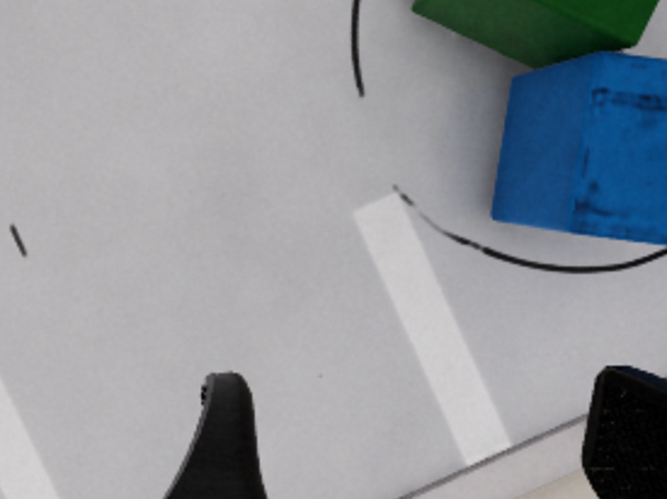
hey which is further back, pixel 386,66 or the blue cube located at 634,146
Answer in a sentence.

Out of pixel 386,66 and the blue cube located at 634,146, the one further from the camera is pixel 386,66.

Give me the depth of pixel 665,463. (in mm) Answer in a sentence.

Pixel 665,463 sits 118 mm from the camera.

How far does the blue cube located at 634,146 sit from pixel 479,52 (mm)? Answer in a sentence.

Pixel 479,52 and the blue cube located at 634,146 are 62 mm apart.

